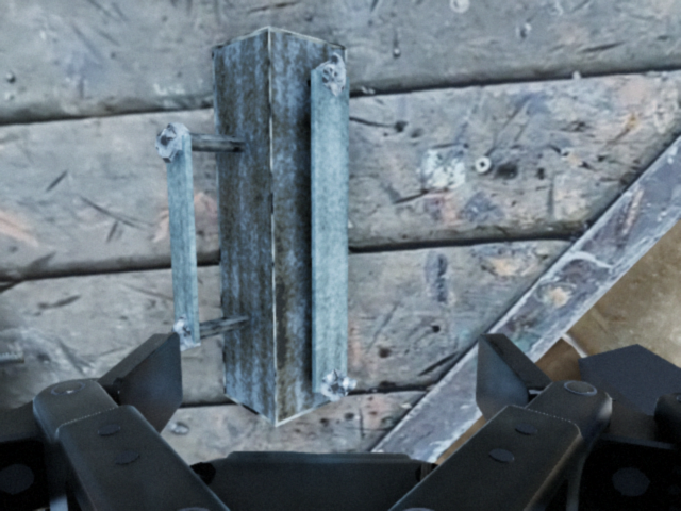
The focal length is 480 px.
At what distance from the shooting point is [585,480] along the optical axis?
0.090m

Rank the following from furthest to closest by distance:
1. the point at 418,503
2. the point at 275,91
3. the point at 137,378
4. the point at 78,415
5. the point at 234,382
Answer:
1. the point at 234,382
2. the point at 275,91
3. the point at 137,378
4. the point at 78,415
5. the point at 418,503

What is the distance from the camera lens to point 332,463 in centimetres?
7.3

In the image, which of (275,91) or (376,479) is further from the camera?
(275,91)

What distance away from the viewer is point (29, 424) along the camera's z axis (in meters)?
0.091

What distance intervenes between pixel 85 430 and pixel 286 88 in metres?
0.169

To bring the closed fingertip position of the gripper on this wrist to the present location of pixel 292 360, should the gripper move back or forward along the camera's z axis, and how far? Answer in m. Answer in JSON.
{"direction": "forward", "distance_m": 0.077}

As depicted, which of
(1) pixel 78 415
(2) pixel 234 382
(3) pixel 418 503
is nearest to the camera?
(3) pixel 418 503

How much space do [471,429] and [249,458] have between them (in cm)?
95.7

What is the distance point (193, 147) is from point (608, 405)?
0.176 m

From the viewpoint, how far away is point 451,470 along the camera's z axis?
0.061 metres

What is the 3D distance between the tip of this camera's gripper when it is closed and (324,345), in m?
0.073

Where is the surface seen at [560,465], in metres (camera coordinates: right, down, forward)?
(0.030, 0.029, 0.066)

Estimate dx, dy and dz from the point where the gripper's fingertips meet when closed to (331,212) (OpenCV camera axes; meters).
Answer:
(-0.001, -0.050, 0.065)

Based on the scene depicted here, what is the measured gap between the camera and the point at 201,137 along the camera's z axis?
20.5cm

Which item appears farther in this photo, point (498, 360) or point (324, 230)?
point (324, 230)

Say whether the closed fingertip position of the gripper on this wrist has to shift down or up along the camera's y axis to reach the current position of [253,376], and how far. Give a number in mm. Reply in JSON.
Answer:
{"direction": "down", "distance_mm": 29}

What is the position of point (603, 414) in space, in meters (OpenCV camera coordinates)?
(0.047, 0.029, 0.086)

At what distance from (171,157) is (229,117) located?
0.133 feet

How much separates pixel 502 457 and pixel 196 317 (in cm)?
16.7

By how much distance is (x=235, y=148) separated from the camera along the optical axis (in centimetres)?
21.8

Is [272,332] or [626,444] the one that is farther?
[272,332]

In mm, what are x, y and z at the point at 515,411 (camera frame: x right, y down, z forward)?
(28, 25, 77)

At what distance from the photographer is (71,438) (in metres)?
0.069

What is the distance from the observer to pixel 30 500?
0.291 feet

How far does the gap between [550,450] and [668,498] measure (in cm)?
3.9

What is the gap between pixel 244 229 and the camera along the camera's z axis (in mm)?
228
